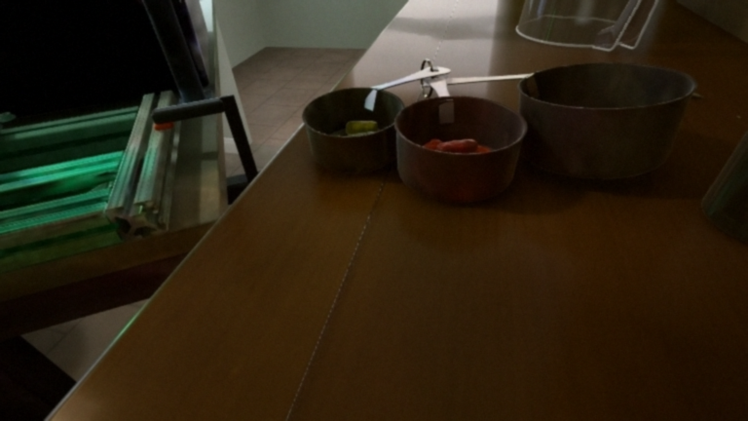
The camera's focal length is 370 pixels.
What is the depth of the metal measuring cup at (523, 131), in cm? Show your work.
Physical span ≈ 20.9 cm
Edge pixels: (305, 128), (676, 134)
Span in pixels = √((676 - 305)² + (134 - 128)²) = 371 px
Distance = focal length × physical span / span in pixels = 370 × 20.9 / 371 = 20.8 cm
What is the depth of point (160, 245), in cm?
35.5
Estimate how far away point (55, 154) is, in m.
0.46
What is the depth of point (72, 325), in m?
1.21
